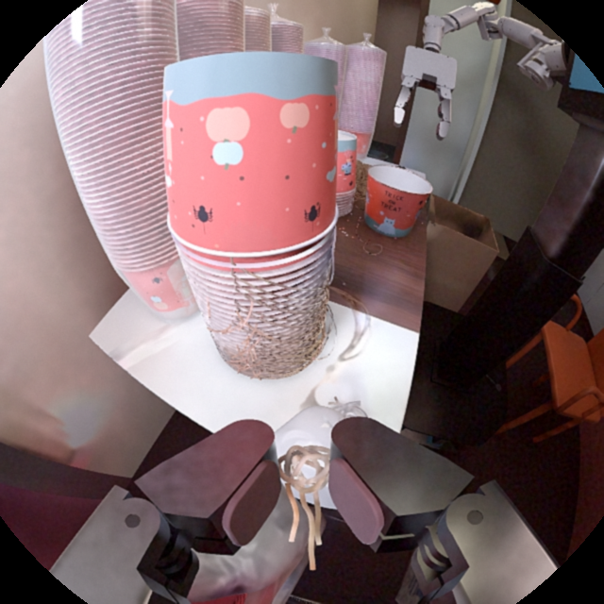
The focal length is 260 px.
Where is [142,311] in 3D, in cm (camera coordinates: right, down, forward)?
(-29.9, 1.9, 41.2)

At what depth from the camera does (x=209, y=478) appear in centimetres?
6.2

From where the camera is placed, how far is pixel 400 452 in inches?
2.77

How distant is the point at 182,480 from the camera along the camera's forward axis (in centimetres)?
5.9

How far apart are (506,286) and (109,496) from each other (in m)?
0.680

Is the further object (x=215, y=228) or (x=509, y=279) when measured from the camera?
(x=509, y=279)

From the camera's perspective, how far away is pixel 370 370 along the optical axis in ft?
1.209

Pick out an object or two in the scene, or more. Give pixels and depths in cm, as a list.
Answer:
- stacked paper buckets (215, 135): 12.0 cm
- orange chair (583, 366): 56.7 cm

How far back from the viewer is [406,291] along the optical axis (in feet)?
1.569

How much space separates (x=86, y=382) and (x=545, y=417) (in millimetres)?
1900

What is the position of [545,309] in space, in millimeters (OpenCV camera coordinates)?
(538, 16, 382)

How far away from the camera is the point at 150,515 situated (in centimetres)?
4.3

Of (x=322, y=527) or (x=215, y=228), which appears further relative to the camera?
(x=322, y=527)

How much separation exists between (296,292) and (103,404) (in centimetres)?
65.1

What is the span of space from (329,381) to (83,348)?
52.7 cm

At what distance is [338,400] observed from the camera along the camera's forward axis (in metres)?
0.333

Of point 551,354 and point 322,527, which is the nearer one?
point 322,527

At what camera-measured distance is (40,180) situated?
0.708 ft
